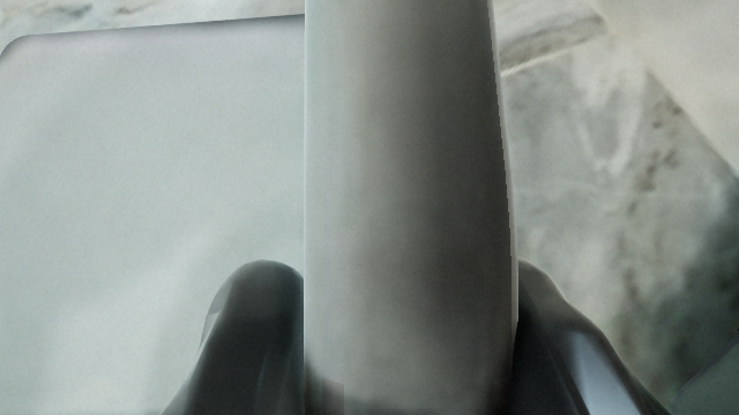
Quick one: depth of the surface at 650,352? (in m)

0.731 m

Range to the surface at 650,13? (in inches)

32.6 in

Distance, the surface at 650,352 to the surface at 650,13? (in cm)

42.2 cm

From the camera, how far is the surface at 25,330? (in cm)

44.4 cm

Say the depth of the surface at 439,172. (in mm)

70 mm

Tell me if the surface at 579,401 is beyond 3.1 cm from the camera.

yep

